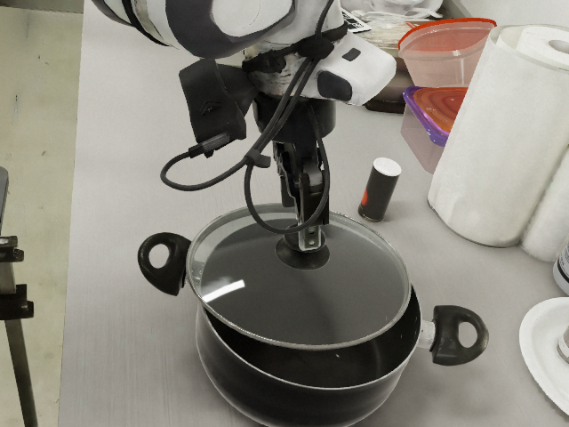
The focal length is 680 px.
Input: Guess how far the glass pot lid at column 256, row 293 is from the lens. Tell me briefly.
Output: The camera is 677mm from the glass pot lid at column 256, row 293.
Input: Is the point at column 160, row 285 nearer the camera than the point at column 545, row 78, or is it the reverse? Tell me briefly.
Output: Should be the point at column 160, row 285.
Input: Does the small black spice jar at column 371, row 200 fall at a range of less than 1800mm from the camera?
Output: Yes
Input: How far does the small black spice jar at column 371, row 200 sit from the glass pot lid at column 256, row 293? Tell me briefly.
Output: About 352mm.
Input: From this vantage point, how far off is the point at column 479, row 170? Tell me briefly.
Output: Its depth is about 947mm.
